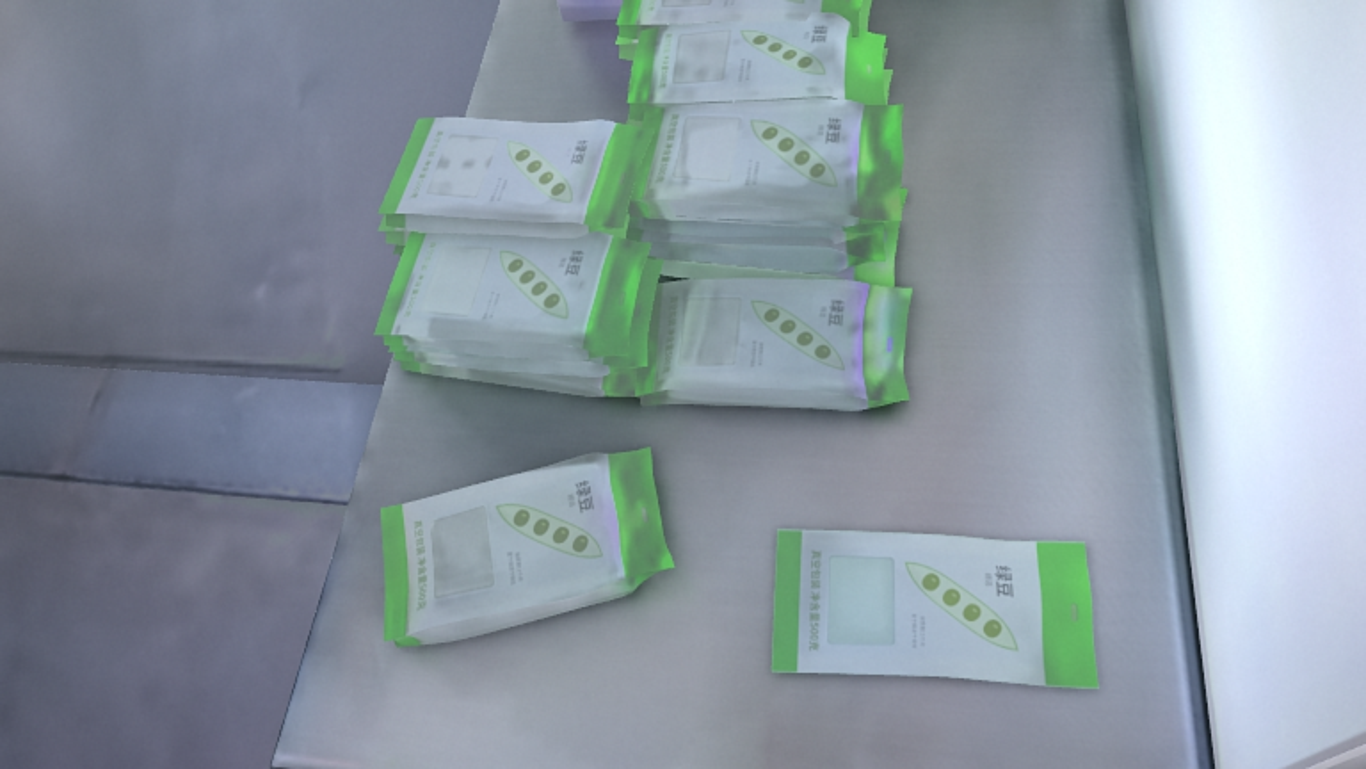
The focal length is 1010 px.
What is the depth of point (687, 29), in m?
1.121
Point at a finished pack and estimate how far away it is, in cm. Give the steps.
Location: (771, 356)
Opposite edges: (771, 407), (775, 278)
Size in pixels = √((775 - 771)² + (407 - 278)²) = 129 px
Real size ≈ 14.0 cm
Distance from the camera = focal length · real size / size in pixels = 1010 · 14.0 / 129 = 109.6 cm
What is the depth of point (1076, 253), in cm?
105.1
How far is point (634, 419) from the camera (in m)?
1.038
